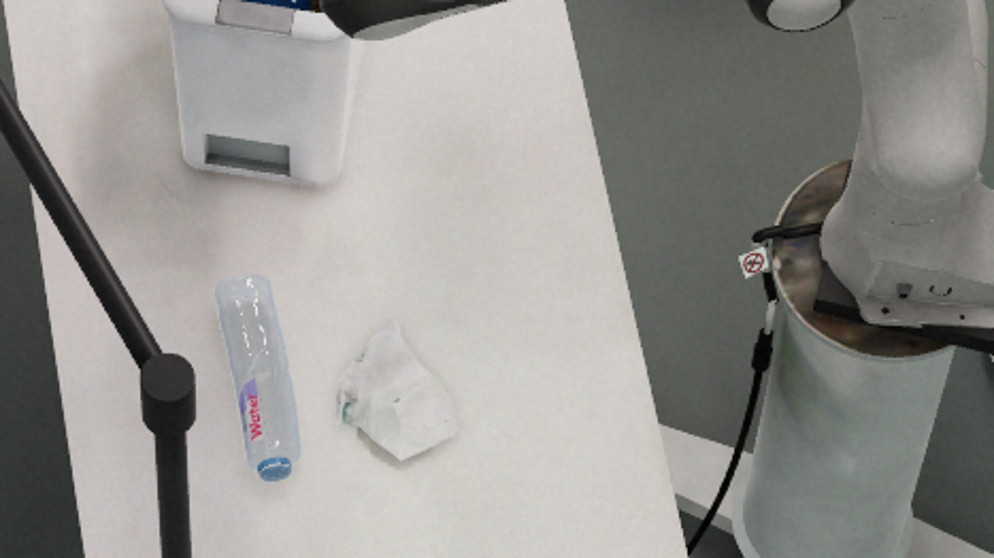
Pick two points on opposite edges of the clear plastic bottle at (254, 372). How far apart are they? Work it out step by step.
Real span ~ 5.8 cm
Edges: (232, 377), (289, 366)
Span in pixels = sqrt((289 - 232)**2 + (377 - 366)**2) = 58 px
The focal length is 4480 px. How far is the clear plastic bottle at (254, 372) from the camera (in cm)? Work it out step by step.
Distance = focal length * real span / span in pixels = 4480 * 5.8 / 58 = 448.0 cm
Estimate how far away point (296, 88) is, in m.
4.471
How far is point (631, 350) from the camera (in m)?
4.558
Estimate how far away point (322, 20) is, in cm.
435.8
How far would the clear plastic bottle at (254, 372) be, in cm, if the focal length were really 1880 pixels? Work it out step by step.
Distance = focal length * real span / span in pixels = 1880 * 5.8 / 58 = 188.0 cm
